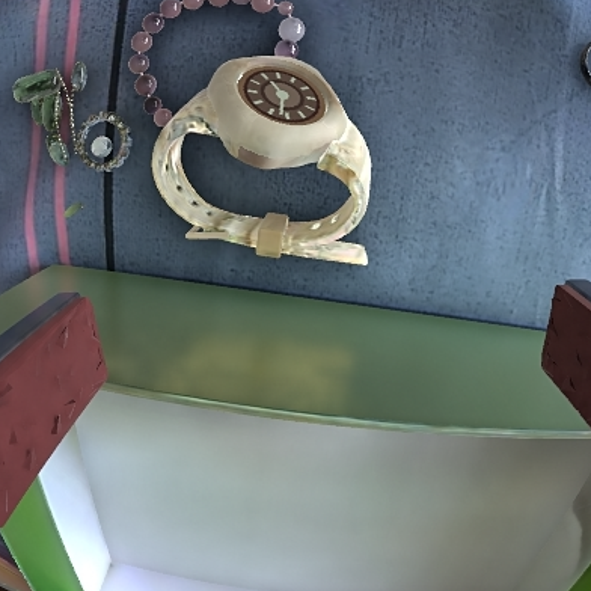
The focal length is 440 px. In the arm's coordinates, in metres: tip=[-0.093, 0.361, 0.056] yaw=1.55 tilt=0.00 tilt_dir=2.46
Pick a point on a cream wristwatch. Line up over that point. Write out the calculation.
Cream wristwatch: pixel (254, 91)
Where the gripper would land: (323, 238)
Gap right in the image ~ -0.018 m
Gap up in the image ~ 0.046 m
Image right, in the arm's axes = (cos(yaw), sin(yaw)) = (cos(1.55), sin(1.55)) = (0.021, 1.000)
Image up, in the arm's axes = (-sin(yaw), cos(yaw)) = (-1.000, 0.021)
Move = gap right * image right + gap up * image up = -0.018 * (0.021, 1.000) + 0.046 * (-1.000, 0.021) = (-0.046, -0.017) m
Goal = tip + move = (-0.093, 0.361) + (-0.046, -0.017) = (-0.139, 0.344) m
Distance to move = sqrt((-0.046)**2 + (-0.017)**2) = 0.049 m
Lined up before the move (within 0.02 m)? 0.049 >= 0.02, so no
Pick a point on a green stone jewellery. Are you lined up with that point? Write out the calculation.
Green stone jewellery: pixel (52, 112)
Where the gripper would land: (323, 238)
Gap right in the image ~ -0.099 m
Gap up in the image ~ 0.051 m
Image right, in the arm's axes = (cos(yaw), sin(yaw)) = (cos(1.55), sin(1.55)) = (0.021, 1.000)
Image up, in the arm's axes = (-sin(yaw), cos(yaw)) = (-1.000, 0.021)
Move = gap right * image right + gap up * image up = -0.099 * (0.021, 1.000) + 0.051 * (-1.000, 0.021) = (-0.053, -0.098) m
Goal = tip + move = (-0.093, 0.361) + (-0.053, -0.098) = (-0.146, 0.263) m
Distance to move = sqrt((-0.053)**2 + (-0.098)**2) = 0.111 m
Lined up (within 0.02 m)? 0.111 >= 0.02, so no
